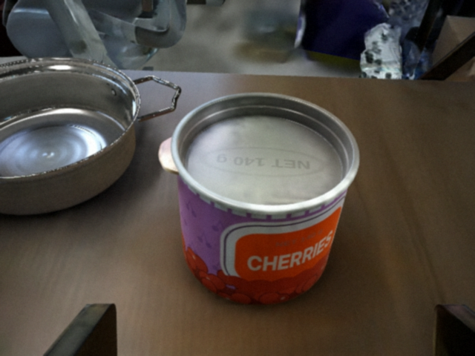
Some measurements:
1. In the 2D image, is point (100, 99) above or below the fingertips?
In the 2D image, point (100, 99) is above the fingertips.
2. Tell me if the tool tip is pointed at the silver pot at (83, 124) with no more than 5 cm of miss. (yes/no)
no
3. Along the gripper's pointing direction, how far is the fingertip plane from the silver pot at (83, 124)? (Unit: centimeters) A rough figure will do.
To be level with the silver pot at (83, 124), the gripper must still advance 13 cm.
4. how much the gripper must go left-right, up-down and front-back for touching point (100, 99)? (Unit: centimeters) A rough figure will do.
From the current fingertip position, point (100, 99) is reached by moving 9 cm to the left, 7 cm up and 13 cm forward.
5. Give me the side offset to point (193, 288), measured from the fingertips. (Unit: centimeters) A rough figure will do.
The left/right displacement of point (193, 288) relative to the tool tip is 3 cm to the left.
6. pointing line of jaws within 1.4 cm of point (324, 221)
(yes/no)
no
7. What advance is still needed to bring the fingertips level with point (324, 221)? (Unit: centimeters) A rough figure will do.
In the pointing direction, the distance still to close between the jaws and point (324, 221) is 2 cm.
